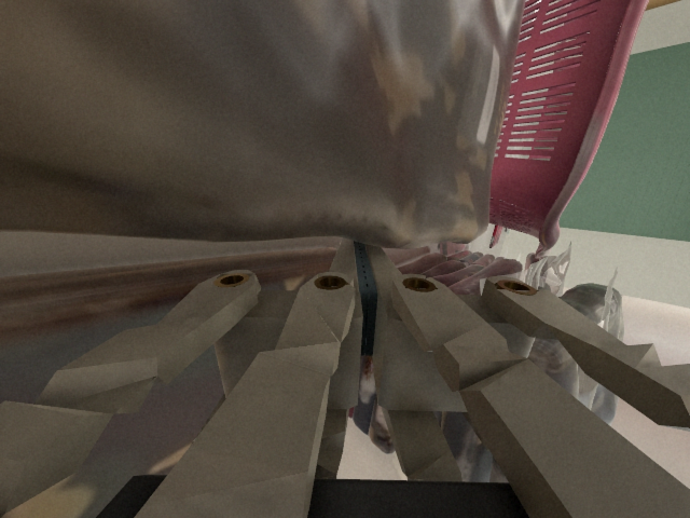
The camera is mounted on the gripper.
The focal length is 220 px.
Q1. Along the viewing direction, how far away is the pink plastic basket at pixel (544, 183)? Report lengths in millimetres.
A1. 231 millimeters

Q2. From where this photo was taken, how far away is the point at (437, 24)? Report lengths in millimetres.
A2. 79 millimeters

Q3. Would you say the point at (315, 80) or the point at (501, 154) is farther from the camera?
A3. The point at (501, 154)

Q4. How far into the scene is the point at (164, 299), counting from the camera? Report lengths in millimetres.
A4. 96 millimeters

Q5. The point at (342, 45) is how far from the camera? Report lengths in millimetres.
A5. 41 millimeters

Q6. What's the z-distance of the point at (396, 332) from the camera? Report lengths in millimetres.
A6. 39 millimeters

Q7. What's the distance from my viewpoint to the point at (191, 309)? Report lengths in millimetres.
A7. 33 millimeters

